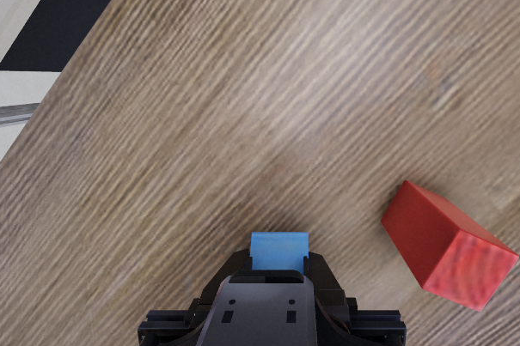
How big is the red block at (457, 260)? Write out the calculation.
True size ≈ 6.1 cm
Edge pixels: (388, 207), (495, 290)
Size in the image = √((495 - 388)² + (290 - 207)²) = 135 px
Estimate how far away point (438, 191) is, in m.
0.17
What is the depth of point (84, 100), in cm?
15.6
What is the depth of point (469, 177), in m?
0.17
